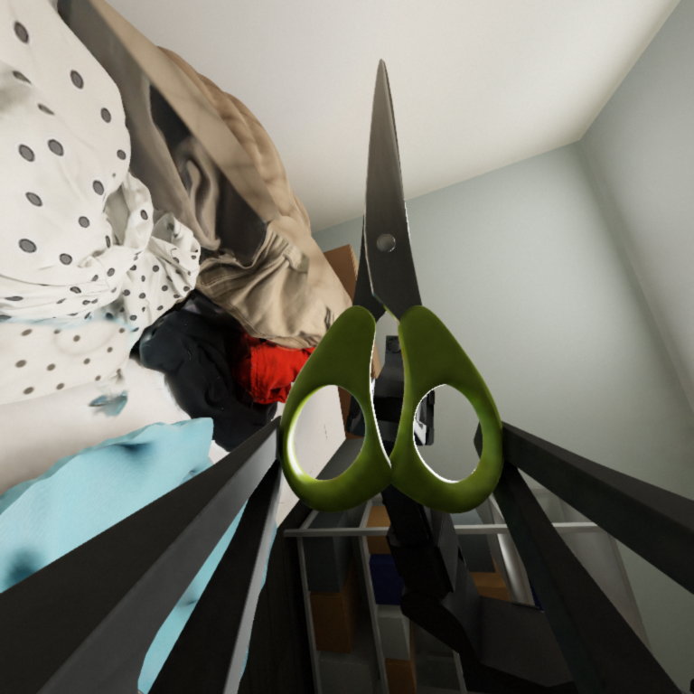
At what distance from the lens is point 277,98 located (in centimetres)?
120.2

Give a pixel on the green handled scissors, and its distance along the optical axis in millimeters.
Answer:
[329,366], 77 millimeters

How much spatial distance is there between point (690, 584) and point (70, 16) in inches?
12.20

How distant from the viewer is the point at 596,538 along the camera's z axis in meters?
1.202

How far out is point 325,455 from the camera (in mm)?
632

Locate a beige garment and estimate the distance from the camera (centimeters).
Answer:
(274, 276), 25.9 centimeters

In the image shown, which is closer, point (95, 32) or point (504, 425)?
point (504, 425)

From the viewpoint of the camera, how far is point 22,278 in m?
0.102

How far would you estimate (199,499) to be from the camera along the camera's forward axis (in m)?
0.041

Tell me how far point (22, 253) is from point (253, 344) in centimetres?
22.7

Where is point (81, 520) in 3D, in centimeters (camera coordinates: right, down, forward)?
(-14.7, 9.6, 12.7)

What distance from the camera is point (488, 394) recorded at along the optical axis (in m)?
0.075

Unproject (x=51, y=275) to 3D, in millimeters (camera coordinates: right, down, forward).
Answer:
(-142, -35, 111)

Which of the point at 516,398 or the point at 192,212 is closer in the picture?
the point at 192,212

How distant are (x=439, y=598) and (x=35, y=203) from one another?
561mm

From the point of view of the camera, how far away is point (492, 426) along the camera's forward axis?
74 mm

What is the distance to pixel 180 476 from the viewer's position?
0.189 metres

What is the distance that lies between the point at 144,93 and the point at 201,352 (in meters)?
0.232

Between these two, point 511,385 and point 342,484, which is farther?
point 511,385
